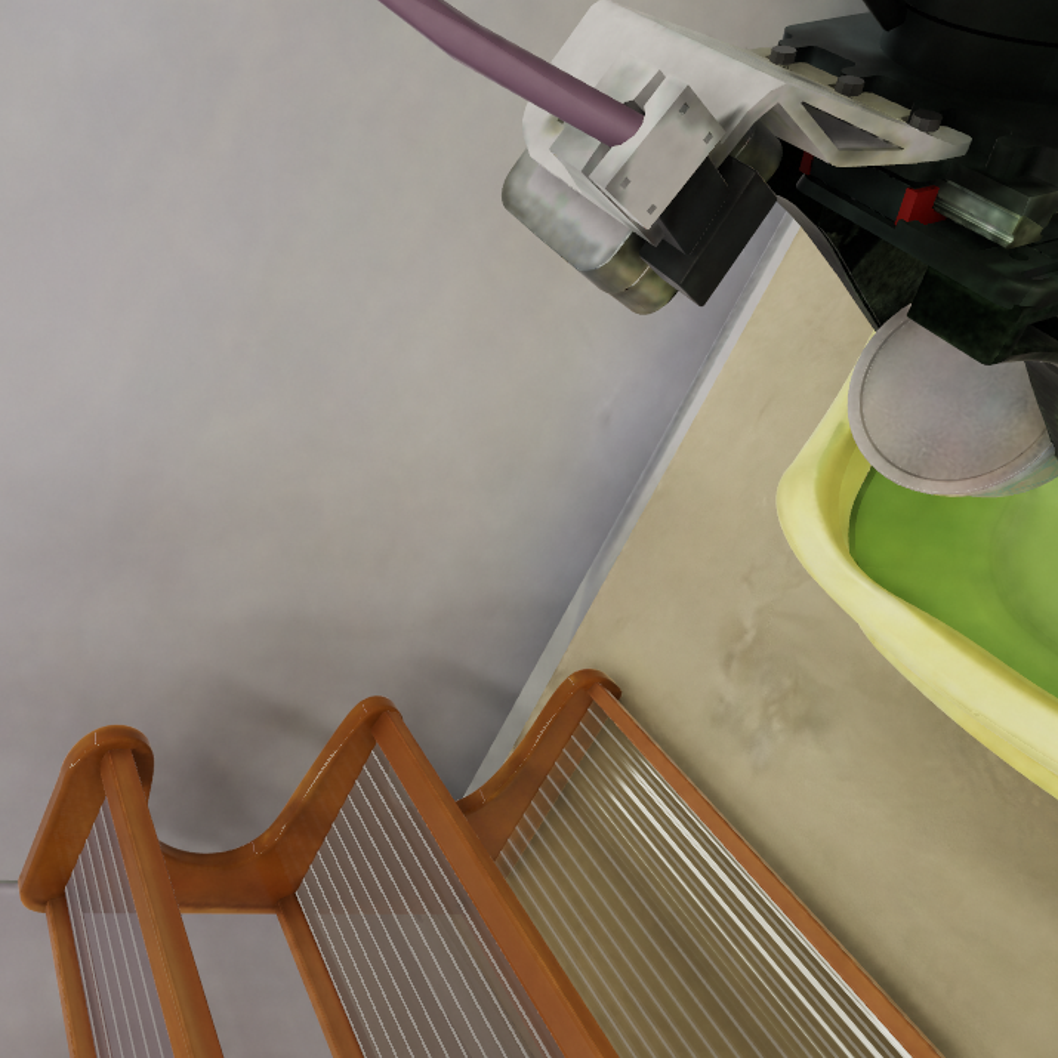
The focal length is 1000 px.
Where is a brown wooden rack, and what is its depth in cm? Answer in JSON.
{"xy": [397, 940], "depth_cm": 49.6}
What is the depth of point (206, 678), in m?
0.62
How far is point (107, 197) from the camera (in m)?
0.47
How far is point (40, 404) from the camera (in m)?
0.50
